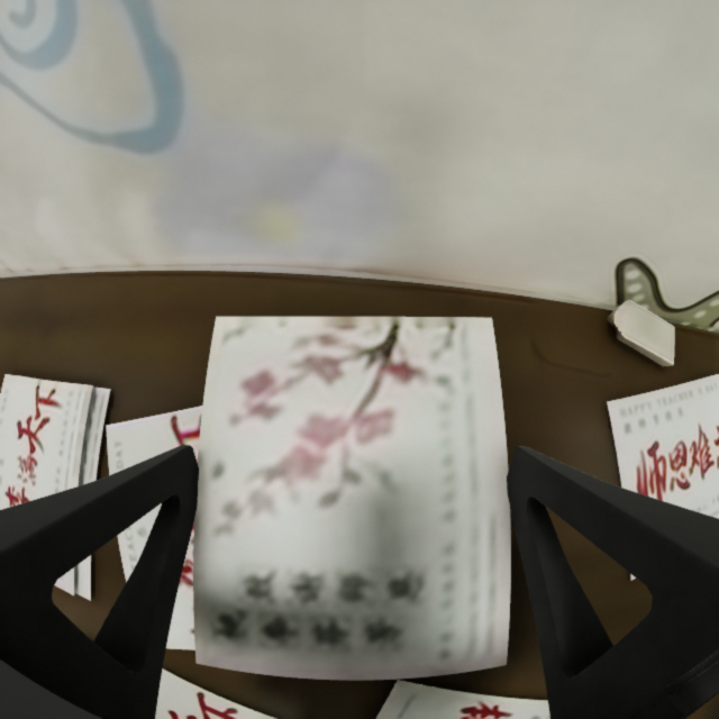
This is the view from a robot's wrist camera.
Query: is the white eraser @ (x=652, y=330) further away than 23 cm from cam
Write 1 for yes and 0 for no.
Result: 0
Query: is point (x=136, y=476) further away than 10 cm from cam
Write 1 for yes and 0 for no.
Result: 0
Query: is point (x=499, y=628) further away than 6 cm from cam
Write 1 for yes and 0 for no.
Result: 1
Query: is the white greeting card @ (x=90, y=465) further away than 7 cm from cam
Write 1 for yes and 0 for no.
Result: 1
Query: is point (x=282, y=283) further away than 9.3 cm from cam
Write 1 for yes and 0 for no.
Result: 1
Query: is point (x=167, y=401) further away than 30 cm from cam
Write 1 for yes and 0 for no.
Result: 0
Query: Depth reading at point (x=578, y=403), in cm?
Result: around 15.0 cm
